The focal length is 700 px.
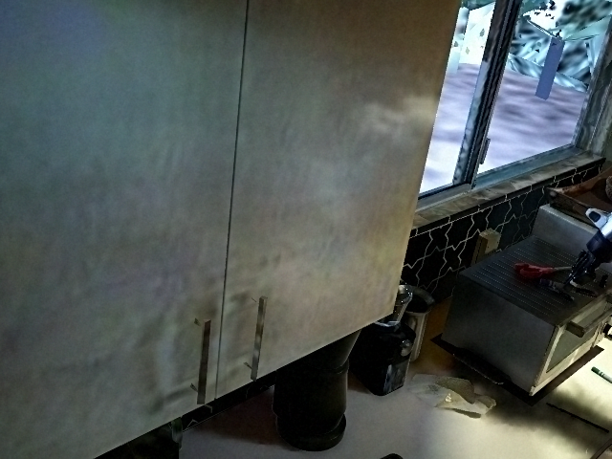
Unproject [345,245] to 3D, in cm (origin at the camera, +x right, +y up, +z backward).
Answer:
(6.6, -2.6, -116.1)

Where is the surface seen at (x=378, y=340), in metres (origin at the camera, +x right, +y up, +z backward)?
(0.182, -0.281, -1.752)

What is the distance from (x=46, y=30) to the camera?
0.666 m

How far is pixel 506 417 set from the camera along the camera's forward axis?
179.9cm

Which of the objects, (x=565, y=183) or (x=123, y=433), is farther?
(x=565, y=183)

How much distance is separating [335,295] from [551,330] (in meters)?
0.805

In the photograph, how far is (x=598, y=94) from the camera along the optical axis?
2.651 m

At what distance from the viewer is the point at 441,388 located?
1834 millimetres

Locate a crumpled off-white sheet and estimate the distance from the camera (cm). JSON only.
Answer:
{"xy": [443, 385], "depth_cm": 186.6}

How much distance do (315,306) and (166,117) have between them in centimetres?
48.7

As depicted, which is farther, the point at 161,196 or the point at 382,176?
the point at 382,176

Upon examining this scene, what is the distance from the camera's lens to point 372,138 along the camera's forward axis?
42.82 inches

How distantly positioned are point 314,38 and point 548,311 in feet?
3.851

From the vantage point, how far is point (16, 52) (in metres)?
0.656

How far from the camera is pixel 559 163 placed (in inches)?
101.15

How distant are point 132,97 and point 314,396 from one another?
966 millimetres

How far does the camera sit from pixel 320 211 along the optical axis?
3.533 ft

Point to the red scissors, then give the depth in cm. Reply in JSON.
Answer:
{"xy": [538, 272], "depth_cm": 191.8}

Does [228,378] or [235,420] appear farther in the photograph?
[235,420]
